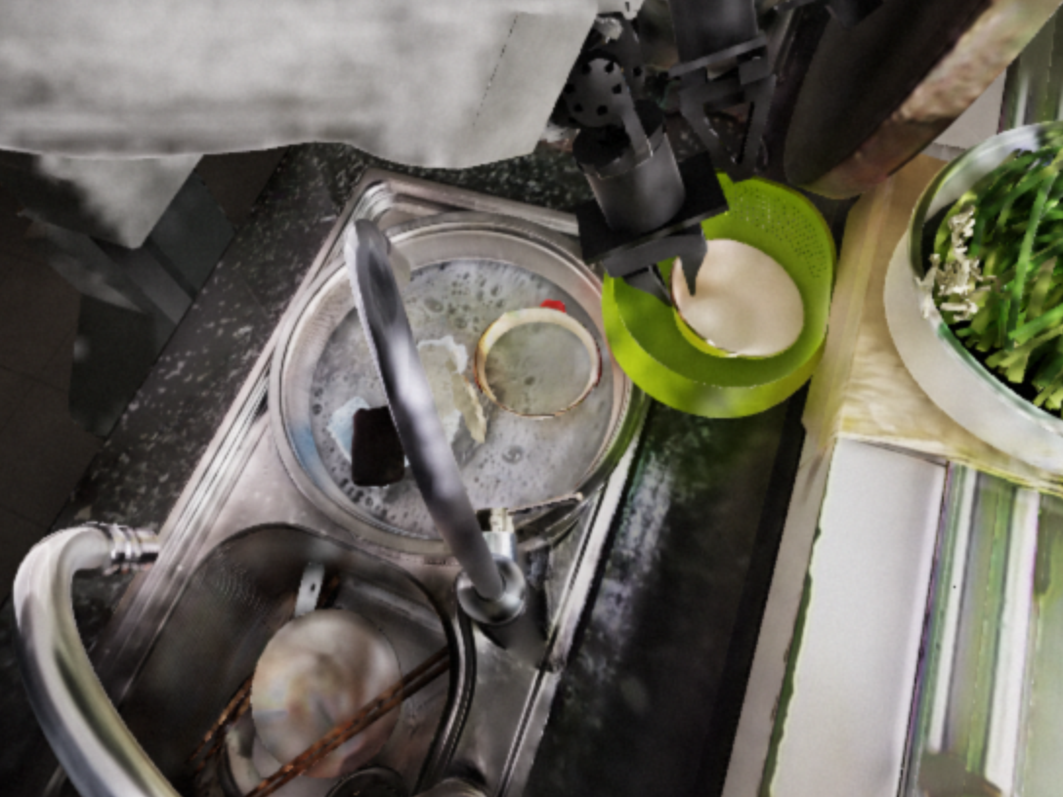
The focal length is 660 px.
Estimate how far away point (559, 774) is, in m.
0.479
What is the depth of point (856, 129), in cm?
47.3
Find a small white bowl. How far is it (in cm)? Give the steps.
Location: (739, 309)
Edge pixels: (672, 298), (803, 298)
Span in the image = 803 - 672 = 131 px
Physical span ~ 10.8 cm
Depth = focal length * physical span / span in the image = 660 * 10.8 / 131 = 54.4 cm
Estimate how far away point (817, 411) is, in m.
0.455
